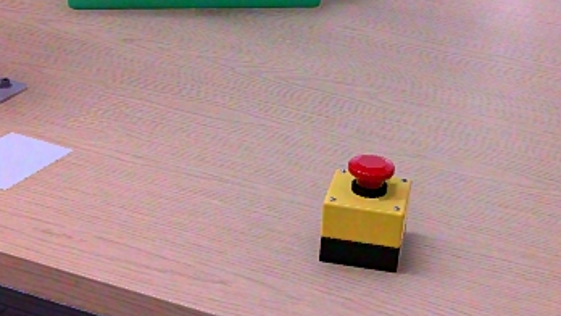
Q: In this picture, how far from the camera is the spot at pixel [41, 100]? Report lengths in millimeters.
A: roughly 1177 mm
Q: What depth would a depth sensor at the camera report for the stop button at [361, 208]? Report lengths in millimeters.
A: roughly 871 mm
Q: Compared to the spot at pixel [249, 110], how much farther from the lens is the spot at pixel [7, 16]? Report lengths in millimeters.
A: roughly 230 mm
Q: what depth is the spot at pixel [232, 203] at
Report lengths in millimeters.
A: roughly 987 mm
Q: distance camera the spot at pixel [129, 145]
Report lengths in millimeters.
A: roughly 1087 mm
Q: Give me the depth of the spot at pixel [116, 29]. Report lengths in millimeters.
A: roughly 1398 mm
